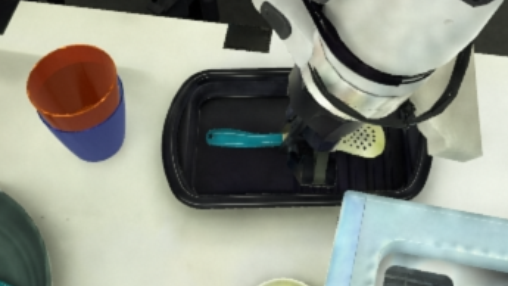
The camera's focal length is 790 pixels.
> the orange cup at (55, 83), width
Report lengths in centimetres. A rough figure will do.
8
